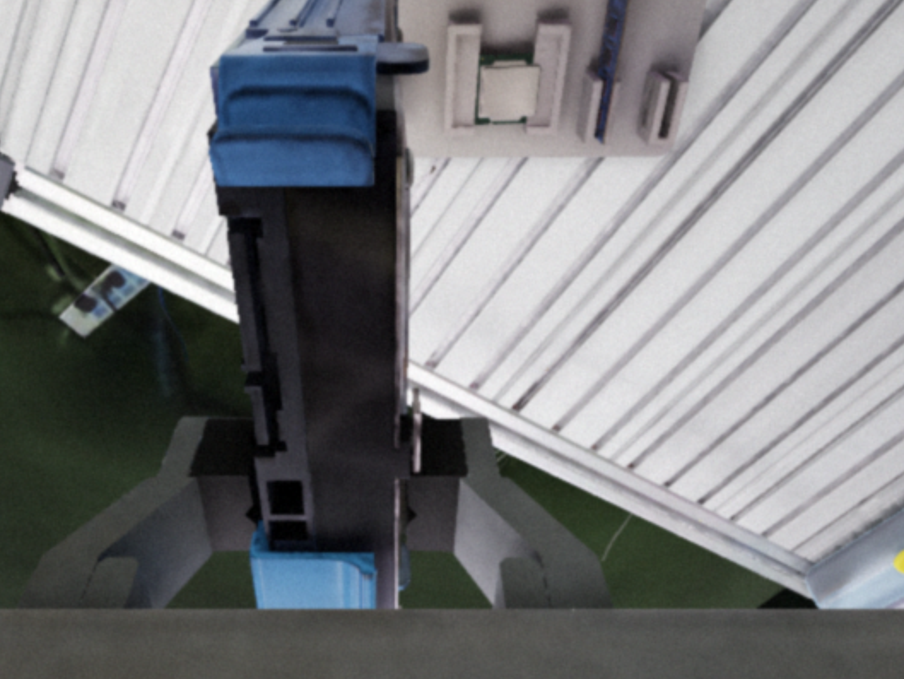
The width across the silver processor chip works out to 3.4 cm.
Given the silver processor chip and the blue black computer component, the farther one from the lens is the silver processor chip.
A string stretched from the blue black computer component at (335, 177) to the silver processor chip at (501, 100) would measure 34.8 cm.
